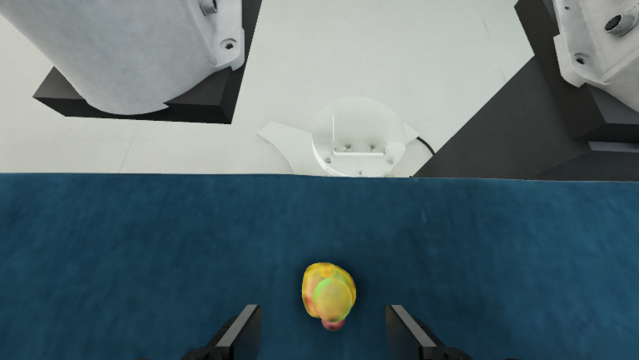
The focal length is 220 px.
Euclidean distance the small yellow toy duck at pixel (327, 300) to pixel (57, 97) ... 0.287 meters
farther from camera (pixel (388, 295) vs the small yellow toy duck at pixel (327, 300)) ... pixel (388, 295)
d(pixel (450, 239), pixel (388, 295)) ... 0.067 meters
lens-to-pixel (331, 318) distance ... 0.122 meters
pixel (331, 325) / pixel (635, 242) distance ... 0.248 meters
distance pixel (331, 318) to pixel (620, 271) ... 0.224 meters
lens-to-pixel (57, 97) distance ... 0.195 meters
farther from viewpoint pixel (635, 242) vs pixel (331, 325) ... pixel (635, 242)
